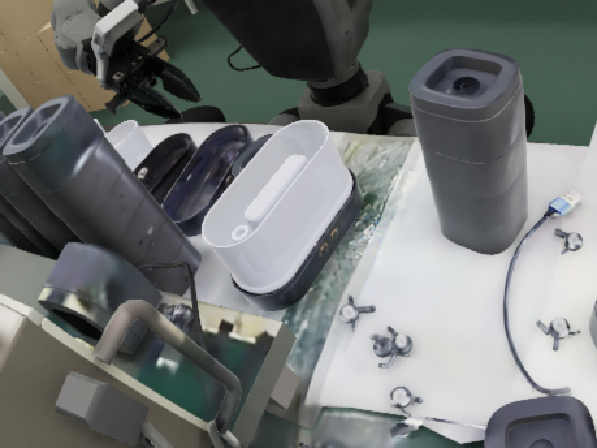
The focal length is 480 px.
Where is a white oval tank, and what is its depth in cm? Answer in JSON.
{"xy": [288, 184], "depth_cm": 44.7}
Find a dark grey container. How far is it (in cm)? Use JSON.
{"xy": [109, 225], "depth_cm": 42.0}
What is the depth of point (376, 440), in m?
0.375
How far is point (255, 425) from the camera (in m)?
0.310
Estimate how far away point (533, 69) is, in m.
1.756
